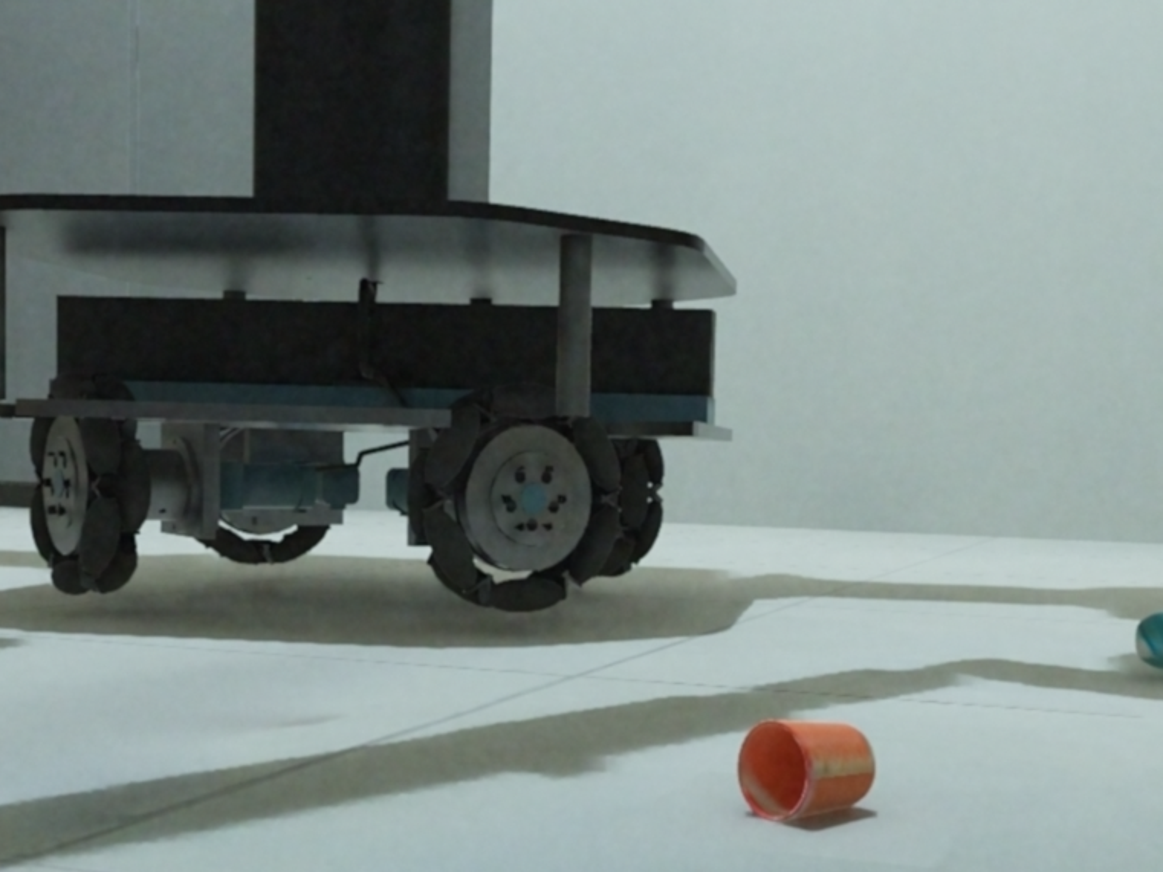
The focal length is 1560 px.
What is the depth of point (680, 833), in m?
0.485
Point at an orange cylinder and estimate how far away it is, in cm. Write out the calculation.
Location: (798, 787)
Edges: (736, 771), (875, 771)
Size in pixels = 875 - 736 = 139 px
True size ~ 4.6 cm
Depth = focal length * true size / size in pixels = 1560 * 4.6 / 139 = 51.6 cm
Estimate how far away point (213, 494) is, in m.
1.053
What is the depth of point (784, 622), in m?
1.118
